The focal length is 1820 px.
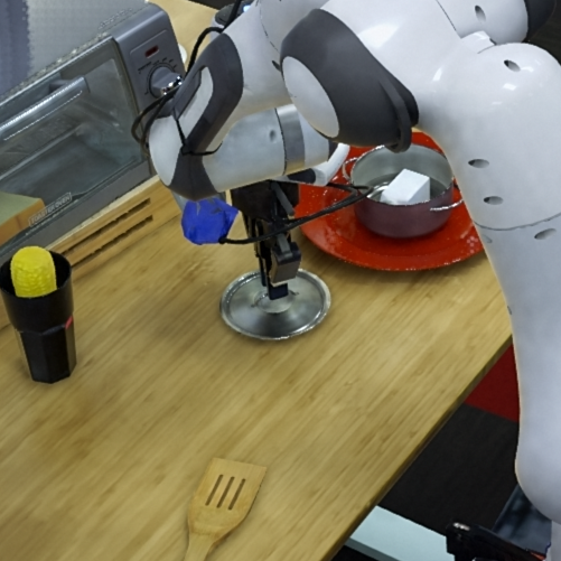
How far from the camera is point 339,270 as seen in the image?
2032 mm

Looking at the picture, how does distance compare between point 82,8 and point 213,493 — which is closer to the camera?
point 213,493

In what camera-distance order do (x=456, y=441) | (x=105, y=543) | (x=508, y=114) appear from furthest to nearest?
(x=456, y=441), (x=105, y=543), (x=508, y=114)

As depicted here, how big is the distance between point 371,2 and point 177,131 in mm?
387

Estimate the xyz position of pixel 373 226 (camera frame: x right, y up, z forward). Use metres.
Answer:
(0.105, 0.061, 2.056)

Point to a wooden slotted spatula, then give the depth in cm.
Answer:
(212, 517), 174.9 cm

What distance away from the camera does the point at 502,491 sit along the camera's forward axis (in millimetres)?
2886

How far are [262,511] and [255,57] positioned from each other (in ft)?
1.59

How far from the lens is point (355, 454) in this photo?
71.43 inches

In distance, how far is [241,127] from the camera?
5.482 ft

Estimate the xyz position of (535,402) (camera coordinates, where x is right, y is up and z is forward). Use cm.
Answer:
(18.8, -9.0, 134.1)

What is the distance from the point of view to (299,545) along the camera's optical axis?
1727mm

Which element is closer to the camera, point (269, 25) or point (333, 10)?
point (333, 10)

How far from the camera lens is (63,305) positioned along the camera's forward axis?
1851 millimetres

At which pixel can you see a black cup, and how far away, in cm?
(40, 316), 184.3 cm

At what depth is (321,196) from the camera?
83.13 inches

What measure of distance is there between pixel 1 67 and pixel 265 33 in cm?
54.9

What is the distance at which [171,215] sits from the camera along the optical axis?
2.11 meters

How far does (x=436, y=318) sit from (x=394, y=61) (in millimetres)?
711
